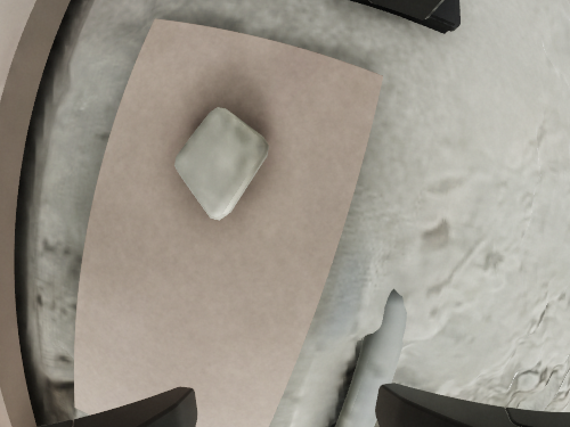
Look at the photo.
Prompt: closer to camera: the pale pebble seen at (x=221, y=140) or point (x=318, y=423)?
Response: the pale pebble seen at (x=221, y=140)

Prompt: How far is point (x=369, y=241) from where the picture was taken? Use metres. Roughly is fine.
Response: 0.12 m

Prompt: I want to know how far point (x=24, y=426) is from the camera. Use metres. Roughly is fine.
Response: 0.09 m

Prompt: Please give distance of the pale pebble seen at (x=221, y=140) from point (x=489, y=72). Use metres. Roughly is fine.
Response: 0.13 m

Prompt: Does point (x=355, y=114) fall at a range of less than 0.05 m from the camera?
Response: nope

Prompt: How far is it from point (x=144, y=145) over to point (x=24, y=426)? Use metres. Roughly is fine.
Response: 0.17 m

